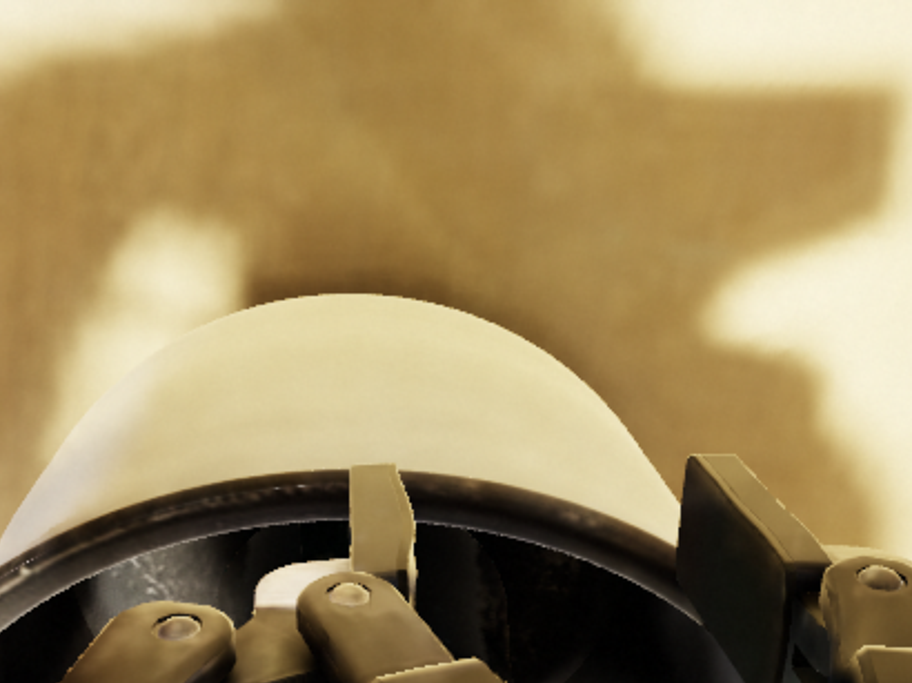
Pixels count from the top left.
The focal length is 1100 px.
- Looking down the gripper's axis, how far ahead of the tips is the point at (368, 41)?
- The point at (368, 41): 17.4 cm.
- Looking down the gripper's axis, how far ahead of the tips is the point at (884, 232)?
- The point at (884, 232): 17.7 cm.
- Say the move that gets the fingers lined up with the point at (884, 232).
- You'd go 14.1 cm right and 0.8 cm up.
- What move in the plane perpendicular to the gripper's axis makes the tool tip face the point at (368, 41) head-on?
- Shift it 1.8 cm left and 6.4 cm up.
